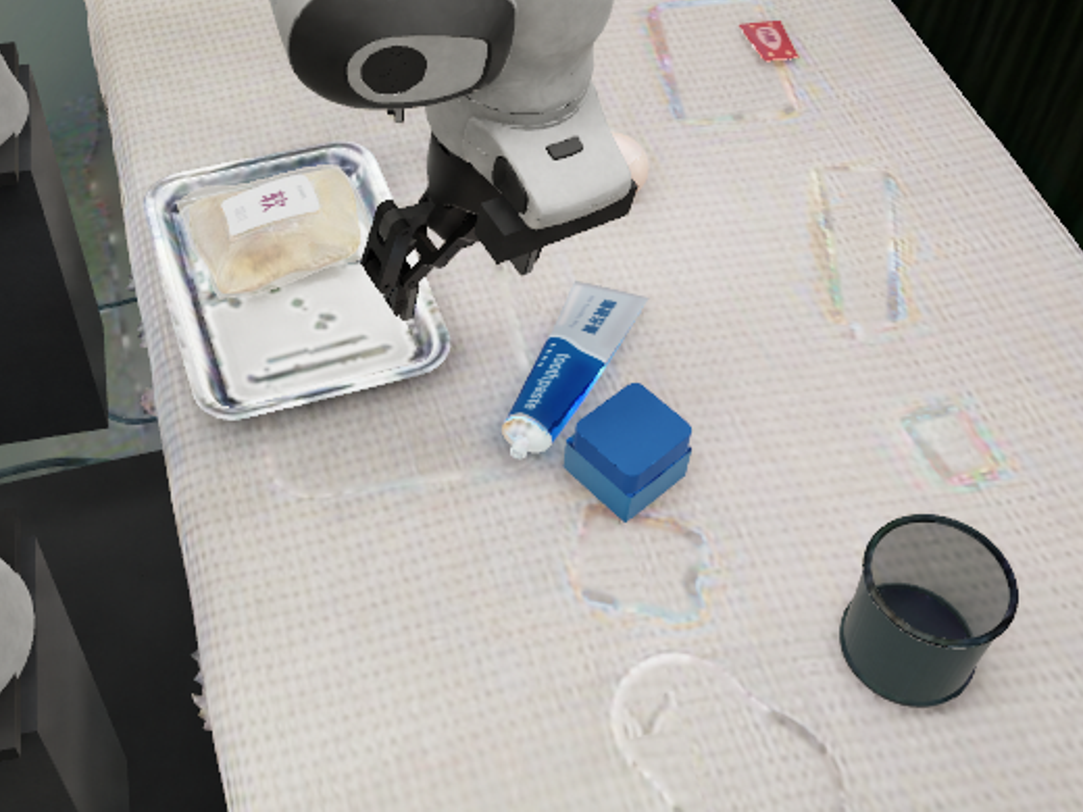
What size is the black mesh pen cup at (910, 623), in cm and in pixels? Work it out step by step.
Physical span ~ 11.9 cm
Edge pixels: (867, 686), (976, 529)
Span in pixels = sqrt((976 - 867)**2 + (686 - 529)**2) = 191 px
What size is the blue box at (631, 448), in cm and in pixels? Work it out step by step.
Physical span ~ 8.0 cm
Edge pixels: (589, 490), (672, 408)
Span in pixels = sqrt((672 - 589)**2 + (490 - 408)**2) = 117 px
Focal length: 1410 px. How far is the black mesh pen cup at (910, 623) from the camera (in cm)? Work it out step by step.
Distance from the camera = focal length * physical span / span in pixels = 1410 * 11.9 / 191 = 87.8 cm
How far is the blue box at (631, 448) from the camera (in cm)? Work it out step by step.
Distance from the camera = focal length * physical span / span in pixels = 1410 * 8.0 / 117 = 96.4 cm
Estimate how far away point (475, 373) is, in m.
1.035
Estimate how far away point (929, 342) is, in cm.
106.0
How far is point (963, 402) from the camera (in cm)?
102.3
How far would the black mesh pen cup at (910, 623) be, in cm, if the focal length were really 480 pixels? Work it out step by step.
Distance from the camera = focal length * physical span / span in pixels = 480 * 11.9 / 191 = 29.9 cm
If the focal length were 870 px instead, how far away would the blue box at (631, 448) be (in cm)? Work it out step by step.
Distance from the camera = focal length * physical span / span in pixels = 870 * 8.0 / 117 = 59.5 cm
